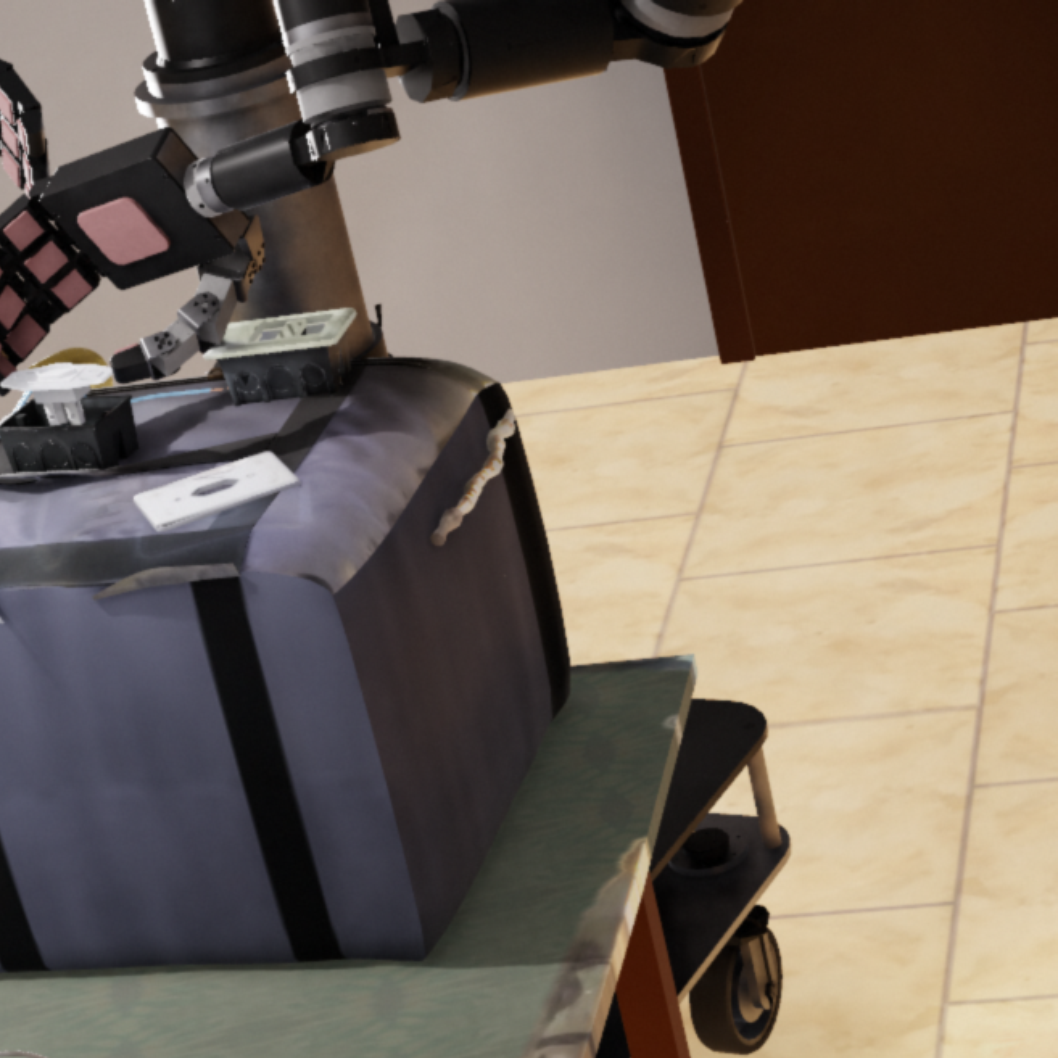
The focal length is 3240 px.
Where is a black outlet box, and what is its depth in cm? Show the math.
Position in the image: (245, 377)
Edge pixels: (228, 386), (350, 360)
Apparent span = sqrt((350 - 228)^2 + (386 - 360)^2) = 125 px
Actual span ≈ 10.5 cm
Depth = focal length * actual span / apparent span = 3240 * 10.5 / 125 = 272.2 cm
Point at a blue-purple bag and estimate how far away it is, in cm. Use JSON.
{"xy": [329, 796], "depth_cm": 249.3}
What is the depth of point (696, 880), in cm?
348.1
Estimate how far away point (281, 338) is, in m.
2.683
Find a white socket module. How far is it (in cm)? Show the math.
Position in the image: (61, 392)
Edge pixels: (56, 363), (56, 424)
Apparent span = 424 - 363 = 61 px
Actual span ≈ 4.9 cm
Depth = focal length * actual span / apparent span = 3240 * 4.9 / 61 = 260.3 cm
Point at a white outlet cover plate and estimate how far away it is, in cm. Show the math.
Position in the image: (252, 479)
Edge pixels: (144, 515), (286, 466)
Apparent span = sqrt((286 - 144)^2 + (515 - 466)^2) = 150 px
Actual span ≈ 11.9 cm
Depth = focal length * actual span / apparent span = 3240 * 11.9 / 150 = 257.0 cm
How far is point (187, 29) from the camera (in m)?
2.940
